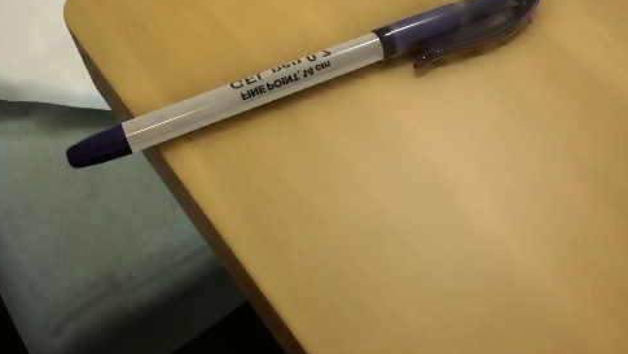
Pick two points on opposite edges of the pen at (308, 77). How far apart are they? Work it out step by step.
Real size ≈ 14.1 cm
Edges: (67, 158), (539, 1)
Size in the image = √((539 − 67)² + (158 − 1)²) = 497 px
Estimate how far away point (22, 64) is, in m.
0.482
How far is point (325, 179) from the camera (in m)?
0.172
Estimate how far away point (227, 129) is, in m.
0.179
